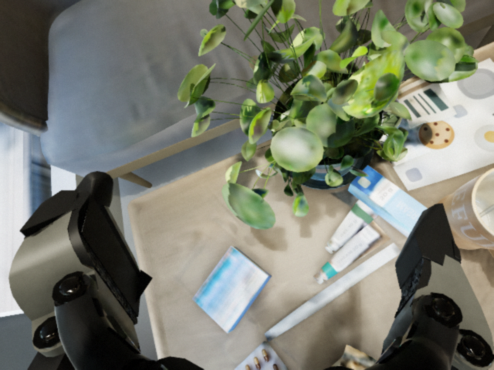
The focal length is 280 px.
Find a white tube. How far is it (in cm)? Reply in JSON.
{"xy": [361, 220], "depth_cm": 43.5}
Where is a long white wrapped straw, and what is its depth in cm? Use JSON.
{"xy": [372, 262], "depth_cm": 41.6}
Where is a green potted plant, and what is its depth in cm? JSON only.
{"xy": [306, 146], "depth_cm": 24.2}
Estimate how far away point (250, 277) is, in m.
0.430
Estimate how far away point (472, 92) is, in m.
0.449
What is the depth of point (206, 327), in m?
0.451
